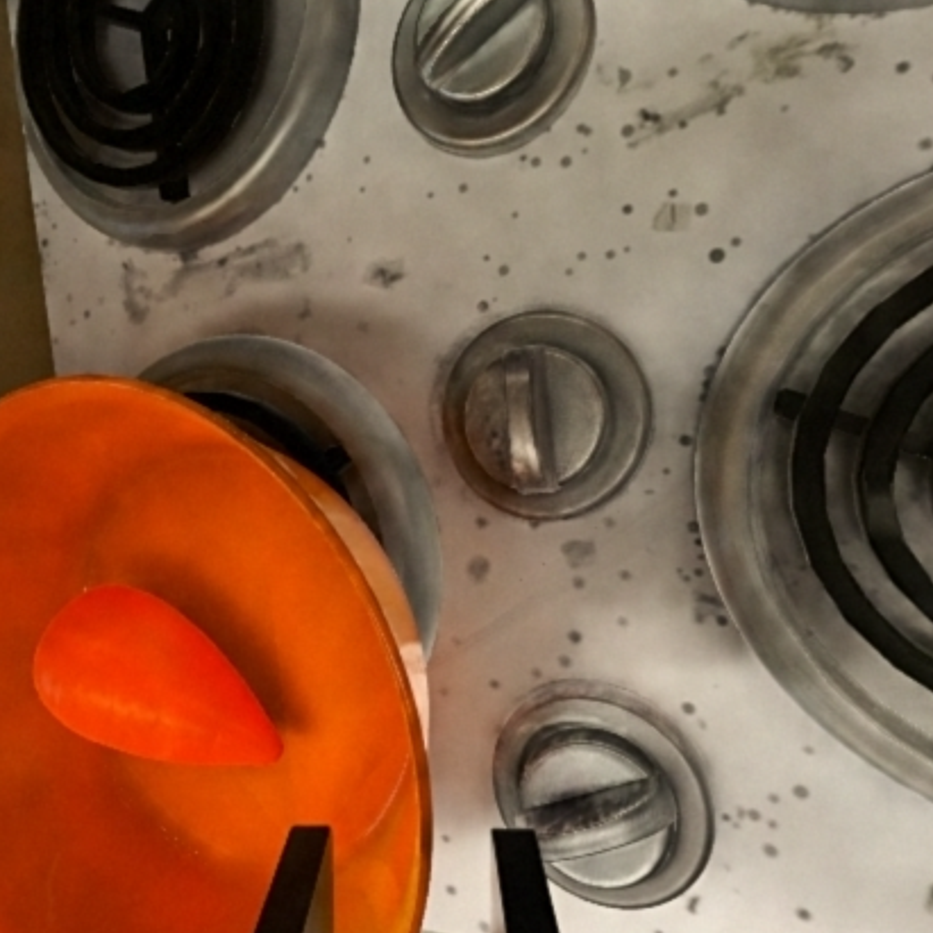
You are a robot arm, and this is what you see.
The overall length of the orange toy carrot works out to 6.8 cm.
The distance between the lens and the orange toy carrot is 15.3 cm.
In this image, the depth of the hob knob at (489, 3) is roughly 14.2 cm.
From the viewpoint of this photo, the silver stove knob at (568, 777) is 15.0 cm away.
